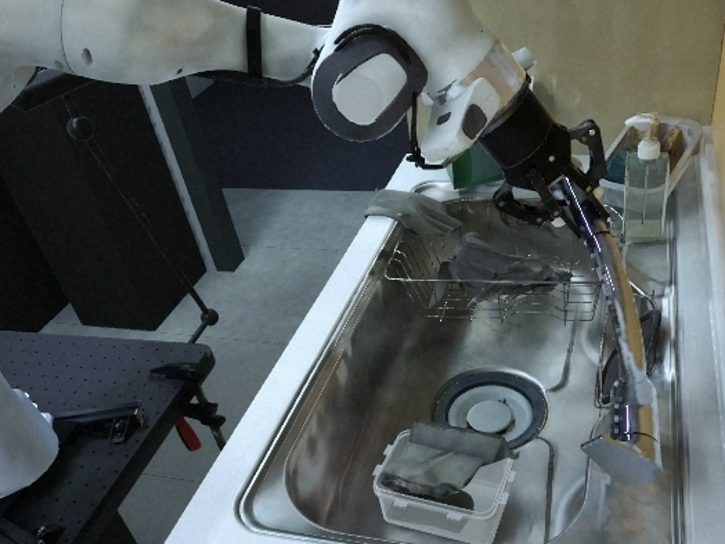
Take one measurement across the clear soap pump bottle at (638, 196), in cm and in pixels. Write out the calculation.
Physical span ~ 6.6 cm
Opposite edges: (624, 196), (666, 198)
Span in the image = sqrt((666 - 624)**2 + (198 - 196)**2) = 42 px
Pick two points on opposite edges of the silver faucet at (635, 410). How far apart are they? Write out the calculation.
Physical span ~ 4.9 cm
Opposite edges: (610, 410), (657, 410)
Span in the image = 657 - 610 = 47 px
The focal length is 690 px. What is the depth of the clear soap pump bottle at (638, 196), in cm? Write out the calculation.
Distance from the camera = focal length * physical span / span in the image = 690 * 6.6 / 42 = 108.4 cm
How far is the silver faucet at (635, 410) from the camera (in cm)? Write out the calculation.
Distance from the camera = focal length * physical span / span in the image = 690 * 4.9 / 47 = 71.9 cm
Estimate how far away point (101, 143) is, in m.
2.233
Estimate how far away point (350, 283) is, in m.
1.145
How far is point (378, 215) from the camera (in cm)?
130.4
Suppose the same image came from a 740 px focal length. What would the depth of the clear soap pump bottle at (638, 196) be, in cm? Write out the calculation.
Distance from the camera = focal length * physical span / span in the image = 740 * 6.6 / 42 = 116.3 cm
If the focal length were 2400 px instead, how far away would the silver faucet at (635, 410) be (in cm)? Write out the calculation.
Distance from the camera = focal length * physical span / span in the image = 2400 * 4.9 / 47 = 250.2 cm
